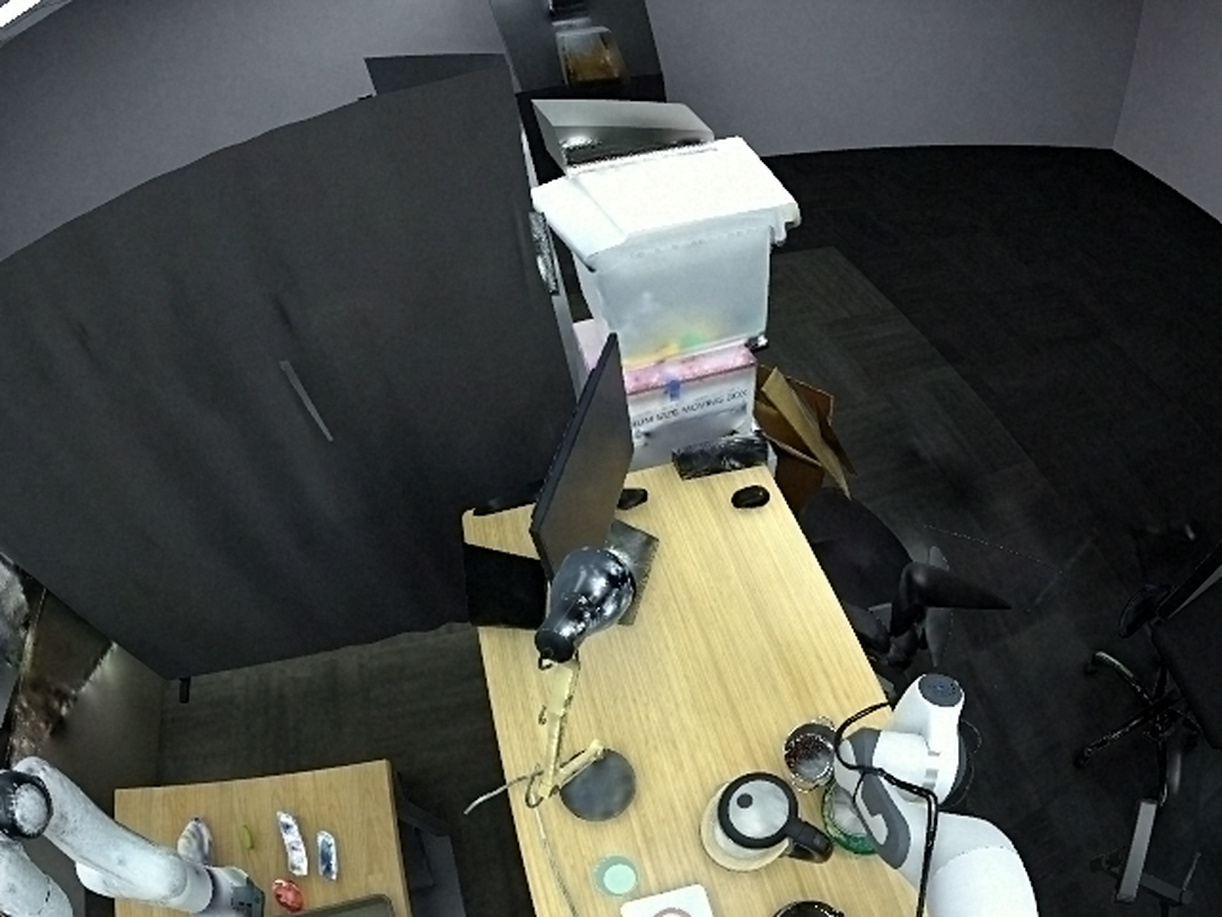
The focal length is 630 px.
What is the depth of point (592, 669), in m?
1.235
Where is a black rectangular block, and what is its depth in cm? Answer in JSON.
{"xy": [728, 451], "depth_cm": 155.4}
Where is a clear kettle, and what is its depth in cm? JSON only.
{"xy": [766, 820], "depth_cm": 79.5}
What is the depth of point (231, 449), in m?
1.331
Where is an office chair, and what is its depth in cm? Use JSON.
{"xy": [1179, 656], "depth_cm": 128.6}
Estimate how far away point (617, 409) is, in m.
1.263
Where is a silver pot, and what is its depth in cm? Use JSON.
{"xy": [804, 772], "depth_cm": 104.2}
